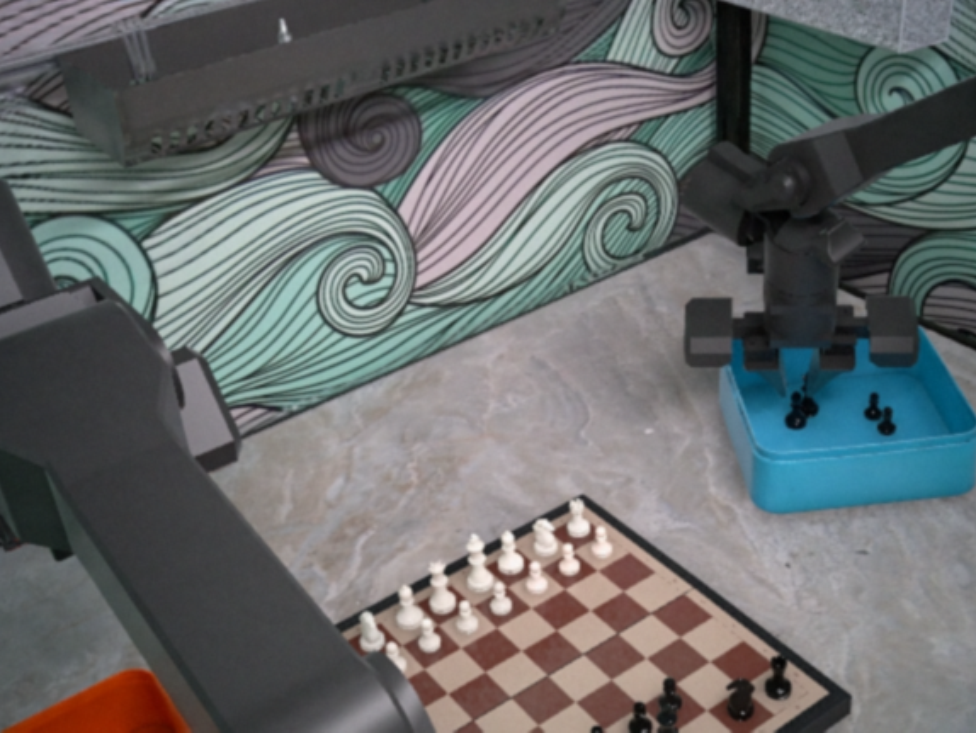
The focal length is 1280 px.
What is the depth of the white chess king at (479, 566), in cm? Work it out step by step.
Real span: about 4.3 cm
Opposite edges: (478, 537), (480, 591)
Apparent span = sqrt((480 - 478)^2 + (591 - 537)^2) = 54 px
Distance from the camera = focal length * real span / apparent span = 1280 * 4.3 / 54 = 101.9 cm
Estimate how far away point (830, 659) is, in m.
0.899
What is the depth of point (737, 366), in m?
1.176
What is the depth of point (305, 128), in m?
1.171
